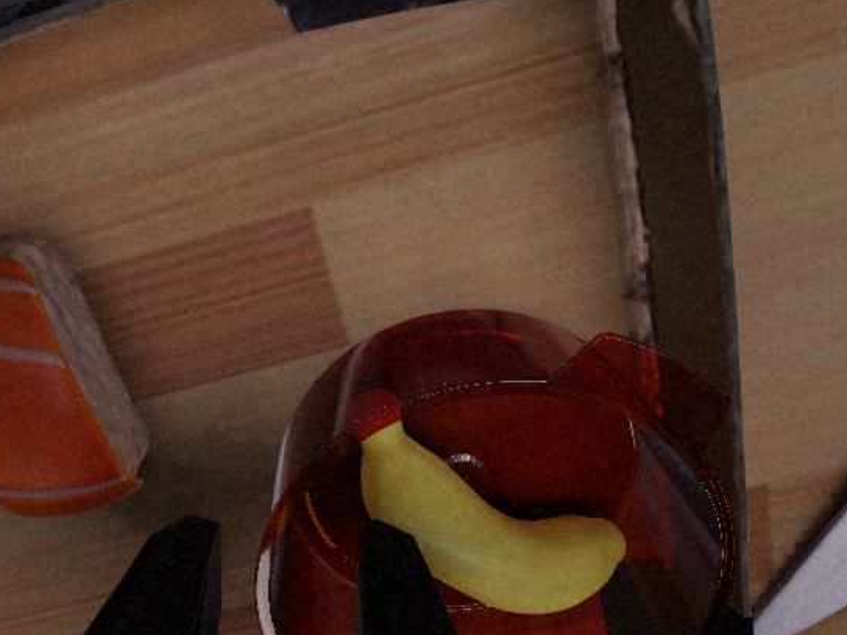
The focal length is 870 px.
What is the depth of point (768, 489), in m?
0.20
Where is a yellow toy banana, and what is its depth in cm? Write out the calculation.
Position in the image: (576, 568)
Endpoints: (360, 473), (600, 587)
Size in pixels = √((600 - 360)² + (587 - 473)²) = 266 px
Real size ≈ 5.7 cm
Distance = focal length · real size / size in pixels = 870 · 5.7 / 266 = 18.6 cm
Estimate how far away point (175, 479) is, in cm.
19.2
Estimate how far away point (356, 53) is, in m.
0.15
